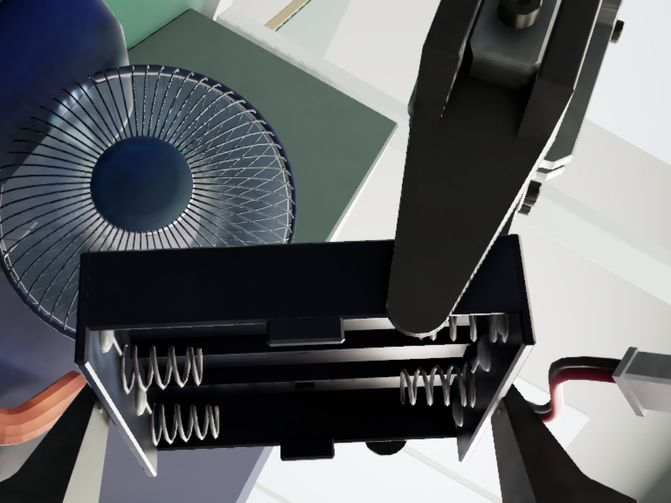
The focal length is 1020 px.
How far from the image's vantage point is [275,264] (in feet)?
0.43

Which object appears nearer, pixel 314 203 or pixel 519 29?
pixel 519 29

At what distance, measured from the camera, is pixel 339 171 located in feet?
3.09

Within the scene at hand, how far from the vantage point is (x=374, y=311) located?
0.13 meters

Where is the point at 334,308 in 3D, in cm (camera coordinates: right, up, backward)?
(0.0, -0.7, -13.0)

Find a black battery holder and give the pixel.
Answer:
[264, 343]

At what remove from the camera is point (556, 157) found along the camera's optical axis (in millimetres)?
214

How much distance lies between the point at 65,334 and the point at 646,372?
0.51 meters

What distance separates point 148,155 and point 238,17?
1.996 feet

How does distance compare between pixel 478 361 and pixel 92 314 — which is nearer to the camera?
pixel 92 314

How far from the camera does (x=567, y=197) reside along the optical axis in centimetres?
115.6

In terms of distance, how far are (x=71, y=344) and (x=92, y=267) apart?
0.61 meters

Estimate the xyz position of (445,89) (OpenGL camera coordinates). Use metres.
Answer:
(0.014, 0.021, -0.133)

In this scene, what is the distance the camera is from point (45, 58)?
2.005ft

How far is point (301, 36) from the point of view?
1.97m

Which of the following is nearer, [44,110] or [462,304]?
[462,304]

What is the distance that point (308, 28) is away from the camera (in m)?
2.00
